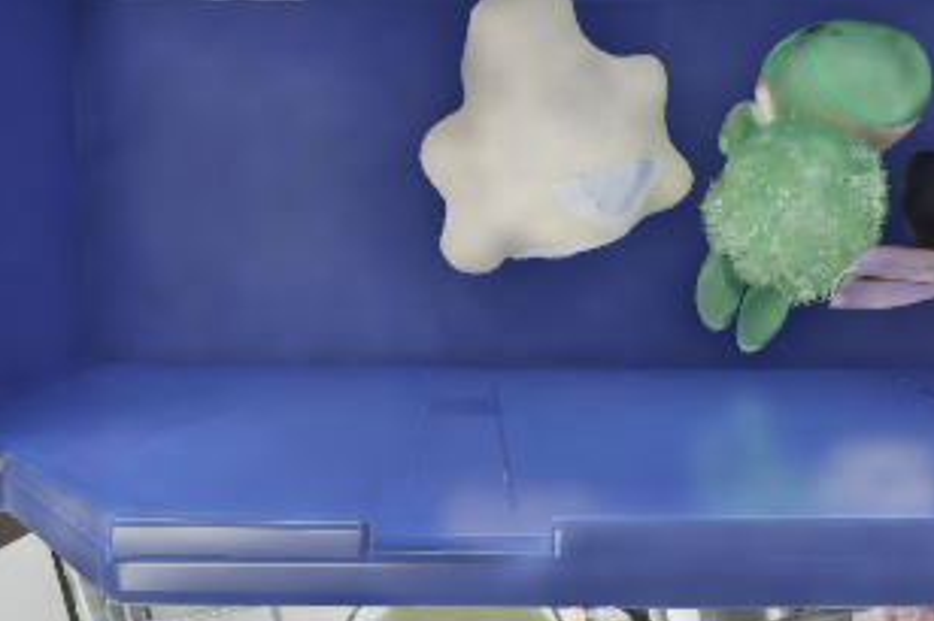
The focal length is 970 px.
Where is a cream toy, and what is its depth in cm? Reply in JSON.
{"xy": [547, 183], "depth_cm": 21.9}
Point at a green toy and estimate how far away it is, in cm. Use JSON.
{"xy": [817, 146], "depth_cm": 22.2}
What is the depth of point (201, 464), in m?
0.166
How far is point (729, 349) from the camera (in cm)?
25.4
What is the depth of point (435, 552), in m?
0.126
